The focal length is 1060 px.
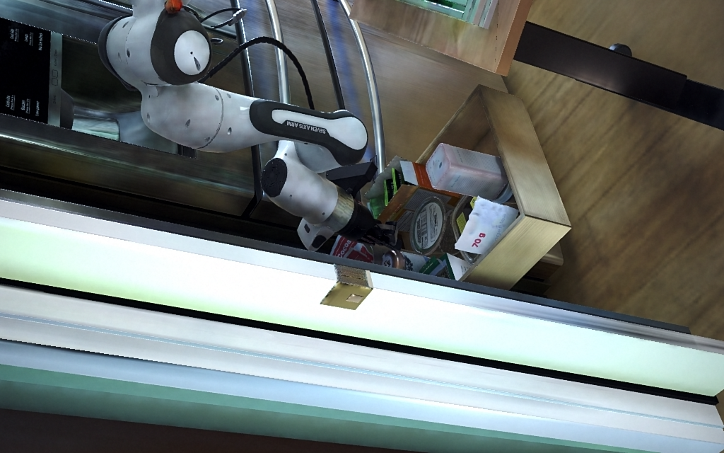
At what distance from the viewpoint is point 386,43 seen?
2.768 m

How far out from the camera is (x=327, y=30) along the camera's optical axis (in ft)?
8.739

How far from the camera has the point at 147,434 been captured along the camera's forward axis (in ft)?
5.445

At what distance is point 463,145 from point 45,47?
85.5 centimetres

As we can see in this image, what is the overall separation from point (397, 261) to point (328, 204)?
0.626 ft

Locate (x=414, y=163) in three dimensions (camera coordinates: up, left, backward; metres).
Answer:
(0.127, -0.106, -2.132)

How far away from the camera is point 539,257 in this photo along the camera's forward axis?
1.915 m

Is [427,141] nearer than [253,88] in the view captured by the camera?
No

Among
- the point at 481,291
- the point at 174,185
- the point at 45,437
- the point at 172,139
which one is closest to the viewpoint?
the point at 45,437

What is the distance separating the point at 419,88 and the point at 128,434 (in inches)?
53.39

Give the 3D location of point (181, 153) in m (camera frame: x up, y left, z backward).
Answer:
(0.154, 0.379, -2.226)

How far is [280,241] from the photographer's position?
2.316 metres

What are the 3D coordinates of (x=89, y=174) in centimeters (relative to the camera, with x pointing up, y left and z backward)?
(10.1, 52.7, -205.1)

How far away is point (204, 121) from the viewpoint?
1.746m

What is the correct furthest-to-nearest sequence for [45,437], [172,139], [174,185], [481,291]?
[174,185], [481,291], [172,139], [45,437]

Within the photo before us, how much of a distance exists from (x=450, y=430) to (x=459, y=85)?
3.865ft

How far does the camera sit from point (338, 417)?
1.787 m

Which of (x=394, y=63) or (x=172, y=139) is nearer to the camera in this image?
(x=172, y=139)

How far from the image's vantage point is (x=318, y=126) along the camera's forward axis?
186.4 centimetres

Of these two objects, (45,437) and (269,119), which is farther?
(269,119)

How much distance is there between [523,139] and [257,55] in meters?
0.755

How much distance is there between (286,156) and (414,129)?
0.715m

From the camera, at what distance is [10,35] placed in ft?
6.829
